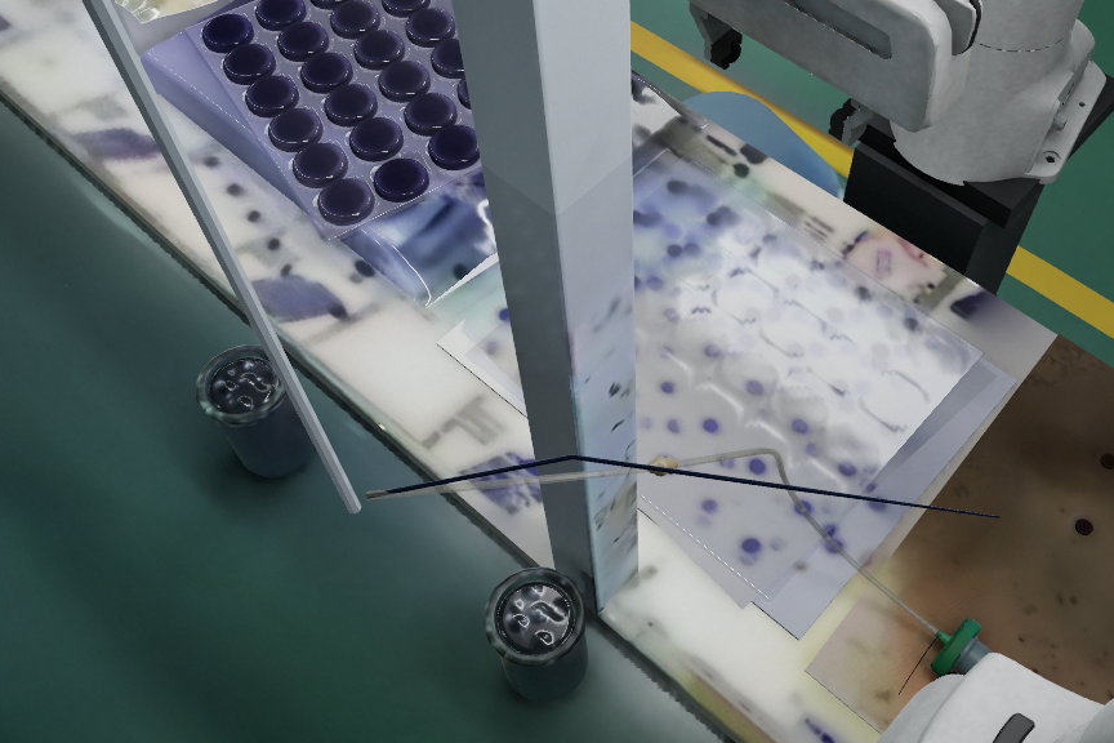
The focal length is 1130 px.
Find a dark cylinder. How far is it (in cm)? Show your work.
Position in the image: (540, 626)
Edge pixels: (486, 634), (585, 634)
Span in the image = 585 - 486 = 99 px
Actual span ≈ 6.3 cm
Depth = focal length * actual span / span in the image = 1130 * 6.3 / 99 = 71.9 cm
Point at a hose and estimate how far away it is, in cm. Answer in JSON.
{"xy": [613, 471], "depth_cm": 51.9}
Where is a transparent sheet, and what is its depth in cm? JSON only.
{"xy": [938, 448], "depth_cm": 87.0}
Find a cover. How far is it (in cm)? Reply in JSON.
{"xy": [342, 22], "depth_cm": 107.3}
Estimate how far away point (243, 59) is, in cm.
104.5
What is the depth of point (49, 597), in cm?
82.7
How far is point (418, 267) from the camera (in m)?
0.947
